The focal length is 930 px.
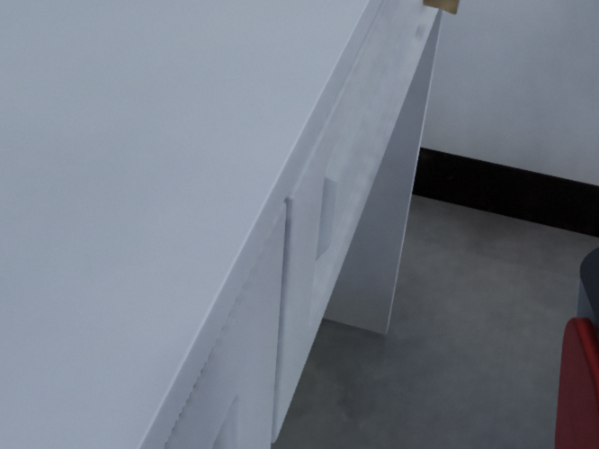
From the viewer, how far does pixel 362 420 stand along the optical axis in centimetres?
114.0

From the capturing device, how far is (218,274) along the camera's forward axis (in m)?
0.255

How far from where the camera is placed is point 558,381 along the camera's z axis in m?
1.205

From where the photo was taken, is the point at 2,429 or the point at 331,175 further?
the point at 331,175

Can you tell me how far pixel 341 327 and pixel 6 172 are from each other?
99.1cm

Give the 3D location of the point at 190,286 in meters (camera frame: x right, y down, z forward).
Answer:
(-0.029, 0.017, 0.251)

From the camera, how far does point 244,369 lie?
1.024 feet

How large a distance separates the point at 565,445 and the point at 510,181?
128.8 cm

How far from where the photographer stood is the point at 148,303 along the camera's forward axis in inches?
9.67

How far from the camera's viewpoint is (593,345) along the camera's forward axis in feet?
0.418

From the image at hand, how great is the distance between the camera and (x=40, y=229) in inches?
10.38

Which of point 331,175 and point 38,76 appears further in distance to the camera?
point 331,175

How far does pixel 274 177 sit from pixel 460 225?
115.8cm

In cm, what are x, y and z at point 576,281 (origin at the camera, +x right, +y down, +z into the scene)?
(39.6, 8.0, 134.2)

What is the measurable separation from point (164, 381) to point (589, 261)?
0.389 feet

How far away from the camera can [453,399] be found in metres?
1.173

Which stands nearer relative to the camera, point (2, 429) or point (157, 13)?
point (2, 429)

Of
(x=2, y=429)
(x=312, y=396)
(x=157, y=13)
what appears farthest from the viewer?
(x=312, y=396)

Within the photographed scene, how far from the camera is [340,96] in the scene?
1.193 feet

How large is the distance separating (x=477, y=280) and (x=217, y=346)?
1100 millimetres

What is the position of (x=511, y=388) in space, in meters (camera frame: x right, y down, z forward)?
(0.267, 0.205, 1.191)

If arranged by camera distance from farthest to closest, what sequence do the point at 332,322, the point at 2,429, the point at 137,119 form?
1. the point at 332,322
2. the point at 137,119
3. the point at 2,429

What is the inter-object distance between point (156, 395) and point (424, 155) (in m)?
1.216
